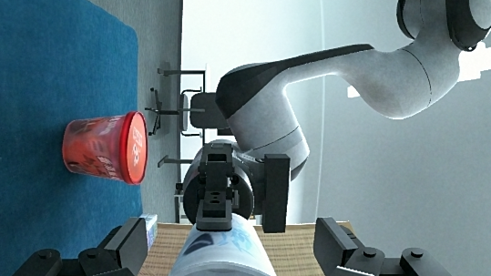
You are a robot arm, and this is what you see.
To land the fingertips on the spot at <211, 193>, translate the gripper 1 cm to the left, 0 cm up and 5 cm forward.
For the TCP to aim directly at the spot at <77, 138>, the required in-plane correction is 23 cm to the left and 1 cm up.
The TCP must translate sideways to align with the red bucket located at <83, 156>, by 22 cm to the left.
The straight-line distance between the gripper tips and the spot at <246, 171> is 19 cm.
The along-axis distance from the fingertips to the red bucket located at <83, 156> works out to 26 cm.
